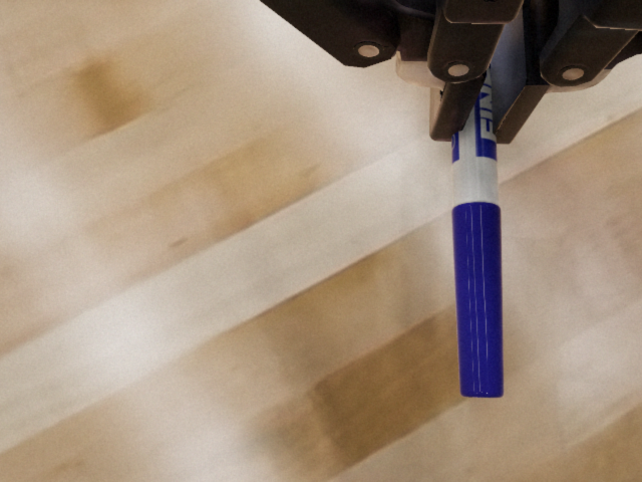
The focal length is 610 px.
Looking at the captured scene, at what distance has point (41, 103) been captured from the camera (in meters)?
0.211

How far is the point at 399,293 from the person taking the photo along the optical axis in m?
0.189

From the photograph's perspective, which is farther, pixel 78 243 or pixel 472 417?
pixel 78 243

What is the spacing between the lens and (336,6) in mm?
103

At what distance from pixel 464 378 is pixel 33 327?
0.133 meters

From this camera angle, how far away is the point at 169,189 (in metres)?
0.201

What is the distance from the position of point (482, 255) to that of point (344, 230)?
59 mm

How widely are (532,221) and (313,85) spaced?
0.085 metres

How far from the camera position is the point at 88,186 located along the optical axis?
0.203 meters

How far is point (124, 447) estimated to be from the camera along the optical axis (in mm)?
183

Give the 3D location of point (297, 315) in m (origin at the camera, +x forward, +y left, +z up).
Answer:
(0.189, 0.007, -0.023)

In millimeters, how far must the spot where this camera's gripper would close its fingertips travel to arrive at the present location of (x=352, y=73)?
55

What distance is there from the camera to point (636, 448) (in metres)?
0.174

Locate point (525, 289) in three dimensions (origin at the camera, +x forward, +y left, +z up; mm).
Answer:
(187, -63, -15)

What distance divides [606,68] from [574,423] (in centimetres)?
10.3

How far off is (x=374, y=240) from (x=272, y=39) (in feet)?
0.260

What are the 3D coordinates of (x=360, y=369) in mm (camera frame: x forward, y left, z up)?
(184, -12, -38)

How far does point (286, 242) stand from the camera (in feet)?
0.639

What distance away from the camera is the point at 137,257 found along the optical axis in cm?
19.6

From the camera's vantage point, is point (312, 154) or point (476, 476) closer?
point (476, 476)

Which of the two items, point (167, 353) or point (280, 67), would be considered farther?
point (280, 67)

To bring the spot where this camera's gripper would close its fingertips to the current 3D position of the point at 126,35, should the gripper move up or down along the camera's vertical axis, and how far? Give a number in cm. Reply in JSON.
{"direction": "up", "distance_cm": 3.6}

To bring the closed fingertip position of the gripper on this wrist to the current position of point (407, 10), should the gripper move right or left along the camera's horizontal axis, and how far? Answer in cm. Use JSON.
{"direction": "left", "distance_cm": 2.4}

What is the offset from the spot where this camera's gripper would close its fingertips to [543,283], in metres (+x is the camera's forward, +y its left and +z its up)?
(0.021, -0.028, -0.048)

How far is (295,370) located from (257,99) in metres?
0.090
